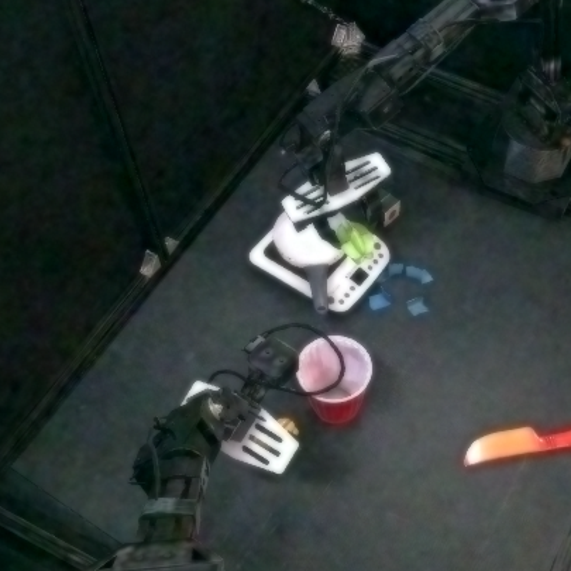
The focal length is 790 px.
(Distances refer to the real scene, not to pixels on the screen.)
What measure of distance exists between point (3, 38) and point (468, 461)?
2.448 feet

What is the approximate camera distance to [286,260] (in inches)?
47.64

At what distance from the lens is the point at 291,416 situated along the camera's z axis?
3.679ft

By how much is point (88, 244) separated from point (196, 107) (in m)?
0.267

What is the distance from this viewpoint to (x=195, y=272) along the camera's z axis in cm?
127.8

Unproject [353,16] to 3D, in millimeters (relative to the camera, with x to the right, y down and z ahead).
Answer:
(130, -498, 1516)

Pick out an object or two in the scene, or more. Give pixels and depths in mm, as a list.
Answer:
- red knife (518, 440): 1069 mm

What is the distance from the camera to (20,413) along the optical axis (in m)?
1.134

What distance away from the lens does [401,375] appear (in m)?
1.146

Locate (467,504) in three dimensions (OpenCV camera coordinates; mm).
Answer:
(244, 294, 1027)

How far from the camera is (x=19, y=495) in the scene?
108.6 centimetres

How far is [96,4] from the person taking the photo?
95.2 centimetres

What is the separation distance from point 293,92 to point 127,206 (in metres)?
0.475

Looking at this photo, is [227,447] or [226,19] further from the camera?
[226,19]

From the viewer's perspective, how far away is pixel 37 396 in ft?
3.786

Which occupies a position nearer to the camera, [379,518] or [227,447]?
[227,447]

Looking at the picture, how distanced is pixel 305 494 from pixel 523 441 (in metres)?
0.314
